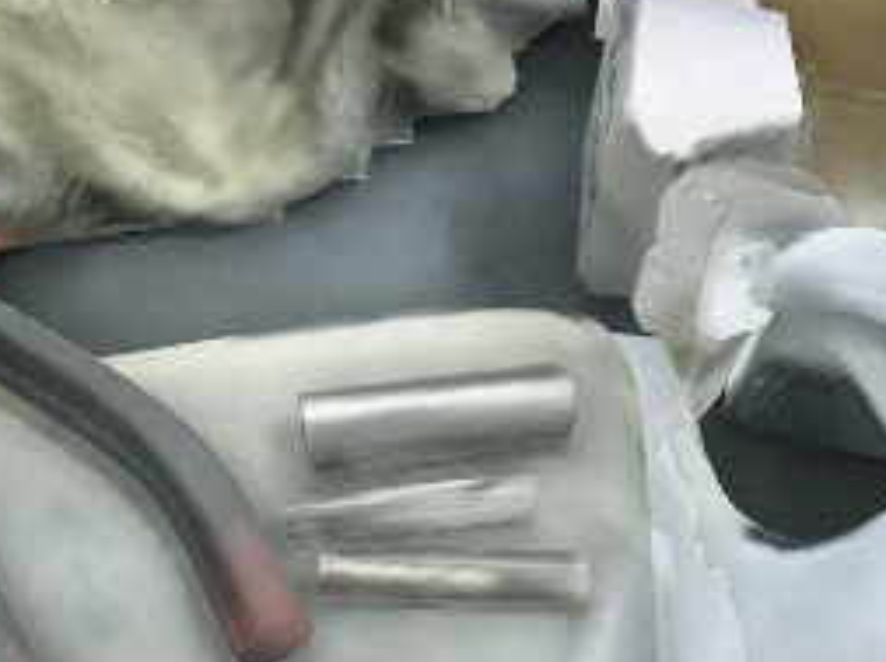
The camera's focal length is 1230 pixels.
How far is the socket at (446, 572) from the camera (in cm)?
20.3
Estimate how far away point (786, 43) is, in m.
0.22
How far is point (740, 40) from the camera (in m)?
0.22
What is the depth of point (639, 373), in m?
0.24
